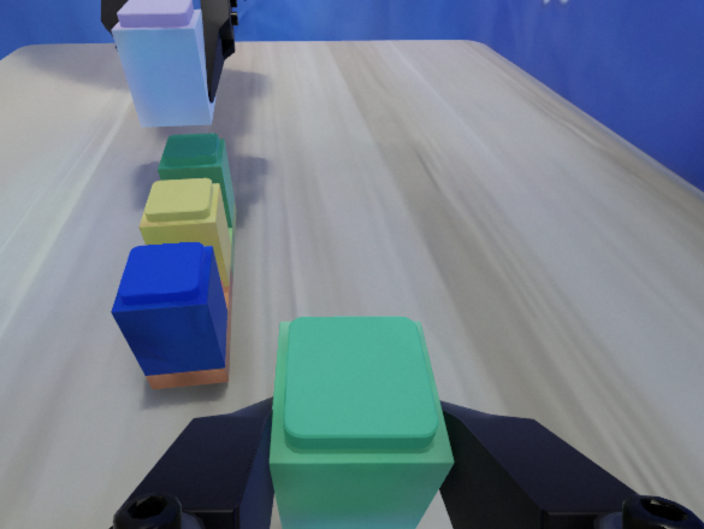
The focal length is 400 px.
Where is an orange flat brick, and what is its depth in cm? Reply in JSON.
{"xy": [181, 381], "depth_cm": 16.6}
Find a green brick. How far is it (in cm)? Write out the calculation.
Location: (370, 454)
Edge pixels: (271, 422), (444, 422)
Span in the image = 444 - 271 = 173 px
Actual span: about 3.1 cm
Distance from the camera = focal length * actual span / span in the image = 400 * 3.1 / 173 = 7.2 cm
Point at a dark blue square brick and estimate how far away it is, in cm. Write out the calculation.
Location: (175, 334)
Edge pixels: (162, 244), (175, 373)
Span in the image = sqrt((175 - 162)^2 + (373 - 244)^2) = 130 px
Actual span: about 5.1 cm
Distance from the camera = focal length * actual span / span in the image = 400 * 5.1 / 130 = 15.7 cm
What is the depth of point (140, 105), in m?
0.177
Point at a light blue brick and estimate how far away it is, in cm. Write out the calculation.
Location: (164, 69)
Edge pixels: (122, 69), (204, 57)
Span in the image = sqrt((204 - 122)^2 + (69 - 57)^2) = 83 px
Actual span: about 3.3 cm
Distance from the camera = focal length * actual span / span in the image = 400 * 3.3 / 83 = 15.9 cm
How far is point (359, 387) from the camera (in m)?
0.073
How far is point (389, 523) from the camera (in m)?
0.091
